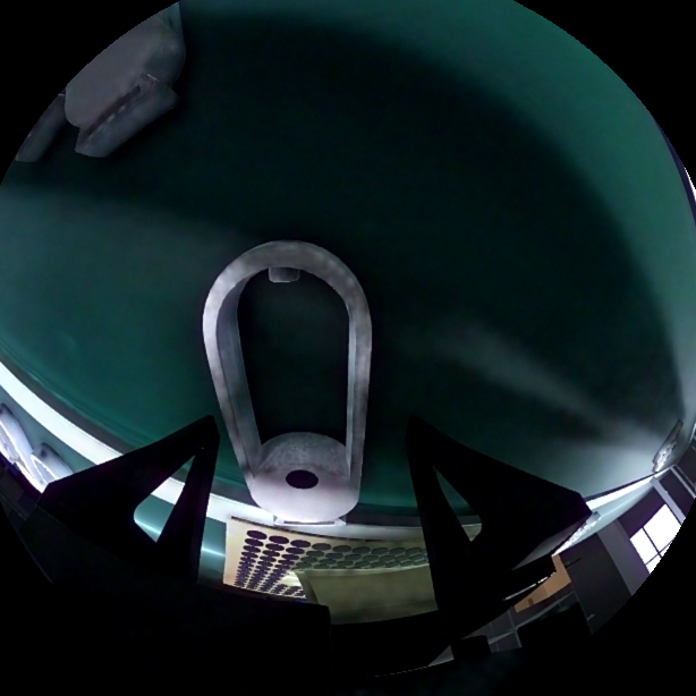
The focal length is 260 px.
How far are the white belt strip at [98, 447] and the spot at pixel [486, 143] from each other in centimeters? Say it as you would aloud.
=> twenty-six centimetres
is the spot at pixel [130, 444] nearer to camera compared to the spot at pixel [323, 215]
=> no
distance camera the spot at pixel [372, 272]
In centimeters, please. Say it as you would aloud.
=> nine centimetres
